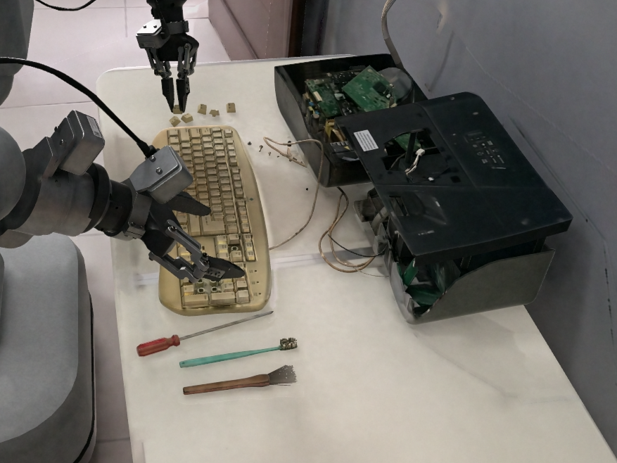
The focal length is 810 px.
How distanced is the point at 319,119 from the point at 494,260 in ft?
1.48

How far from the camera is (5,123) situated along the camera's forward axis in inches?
90.42

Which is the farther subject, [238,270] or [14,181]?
[238,270]

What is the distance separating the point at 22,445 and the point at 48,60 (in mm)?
1606

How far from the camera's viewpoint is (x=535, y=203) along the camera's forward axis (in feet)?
3.67

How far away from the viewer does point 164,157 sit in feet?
2.52

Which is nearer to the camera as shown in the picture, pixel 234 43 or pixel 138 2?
pixel 234 43

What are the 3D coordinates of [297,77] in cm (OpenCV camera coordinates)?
(-2.2, -29.5, 154.0)

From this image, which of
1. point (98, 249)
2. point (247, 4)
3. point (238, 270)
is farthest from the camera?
point (247, 4)

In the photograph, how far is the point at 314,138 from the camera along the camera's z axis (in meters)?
1.45

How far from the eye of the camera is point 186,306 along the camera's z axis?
1.12m

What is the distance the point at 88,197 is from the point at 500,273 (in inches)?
24.40

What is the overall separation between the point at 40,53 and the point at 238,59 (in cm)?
65.5

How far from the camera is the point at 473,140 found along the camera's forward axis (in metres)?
1.21

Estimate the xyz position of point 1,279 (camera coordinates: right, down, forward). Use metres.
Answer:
(-0.559, 0.088, 1.445)

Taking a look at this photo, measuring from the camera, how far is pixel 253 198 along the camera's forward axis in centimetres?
131.2

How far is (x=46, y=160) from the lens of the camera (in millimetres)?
683
